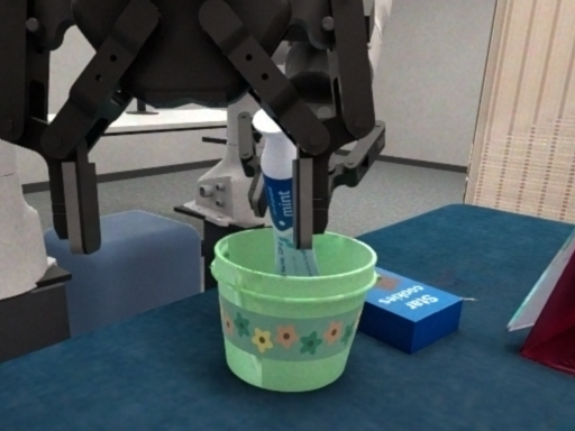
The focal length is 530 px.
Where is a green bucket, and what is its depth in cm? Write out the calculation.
Position in the image: (289, 318)
Endpoints: (220, 306), (360, 314)
Size in the image = sqrt((360 - 220)^2 + (314 - 306)^2) = 140 px
Real size: about 12.4 cm
Distance = focal length * real size / size in the image = 530 * 12.4 / 140 = 46.9 cm
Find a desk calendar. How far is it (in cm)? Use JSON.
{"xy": [555, 304], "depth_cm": 54.1}
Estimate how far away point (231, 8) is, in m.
0.201
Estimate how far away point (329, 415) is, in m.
0.442
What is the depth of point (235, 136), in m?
0.945
